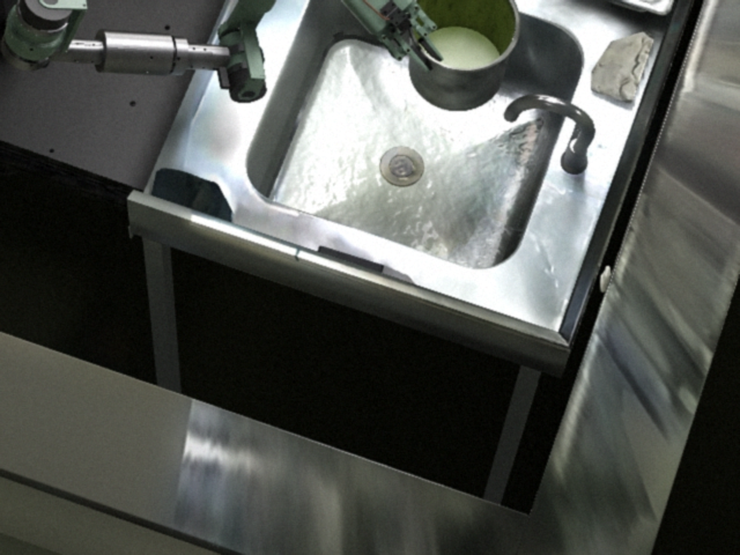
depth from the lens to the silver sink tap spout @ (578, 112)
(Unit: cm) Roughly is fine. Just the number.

417

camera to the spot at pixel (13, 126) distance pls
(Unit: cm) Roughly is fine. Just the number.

494

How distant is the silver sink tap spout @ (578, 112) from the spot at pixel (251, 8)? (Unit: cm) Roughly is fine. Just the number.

58

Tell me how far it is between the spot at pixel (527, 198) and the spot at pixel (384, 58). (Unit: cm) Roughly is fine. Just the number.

40

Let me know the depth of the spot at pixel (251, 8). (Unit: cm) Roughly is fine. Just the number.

417

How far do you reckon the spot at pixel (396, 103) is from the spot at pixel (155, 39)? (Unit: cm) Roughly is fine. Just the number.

68

